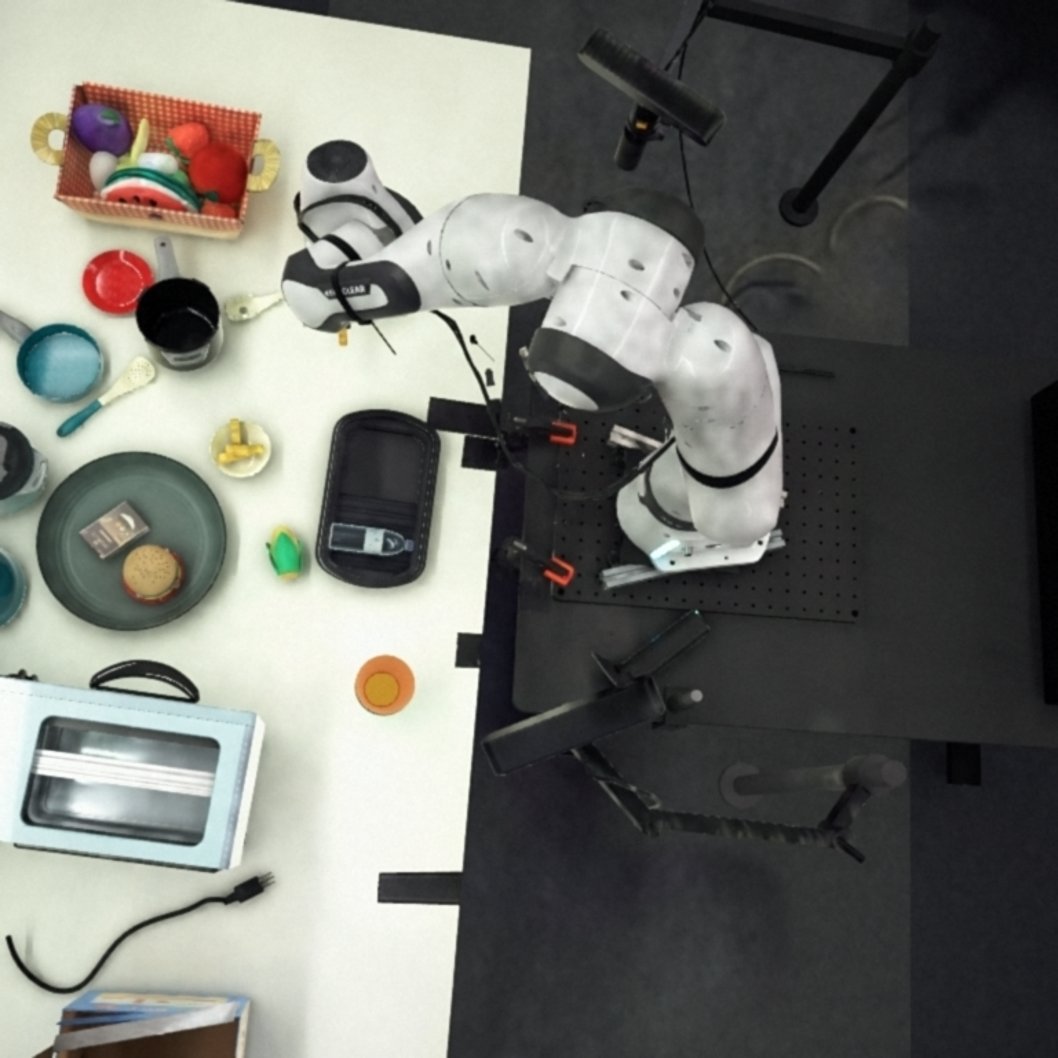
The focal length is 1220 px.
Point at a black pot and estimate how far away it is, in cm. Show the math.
Pixel: (186, 309)
Edge pixels: (158, 266), (199, 368)
Apparent size = sqrt((199 - 158)^2 + (368 - 266)^2) = 110 px
True size: about 15.2 cm
Distance from the camera = focal length * true size / apparent size = 1220 * 15.2 / 110 = 168.6 cm
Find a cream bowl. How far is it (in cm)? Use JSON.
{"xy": [255, 438], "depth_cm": 173.7}
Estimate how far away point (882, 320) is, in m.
2.831
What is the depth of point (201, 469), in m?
1.728
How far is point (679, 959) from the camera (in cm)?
243.4
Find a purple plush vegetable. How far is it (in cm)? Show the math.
Pixel: (101, 130)
Edge pixels: (85, 147), (119, 113)
Apparent size = sqrt((119 - 85)^2 + (147 - 113)^2) = 48 px
True size: about 6.8 cm
Distance from the camera = focal length * true size / apparent size = 1220 * 6.8 / 48 = 172.8 cm
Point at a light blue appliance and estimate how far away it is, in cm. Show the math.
Pixel: (239, 770)
Edge pixels: (112, 860), (137, 660)
Apparent size = sqrt((137 - 112)^2 + (860 - 660)^2) = 202 px
True size: about 23.3 cm
Distance from the camera = focal length * true size / apparent size = 1220 * 23.3 / 202 = 140.7 cm
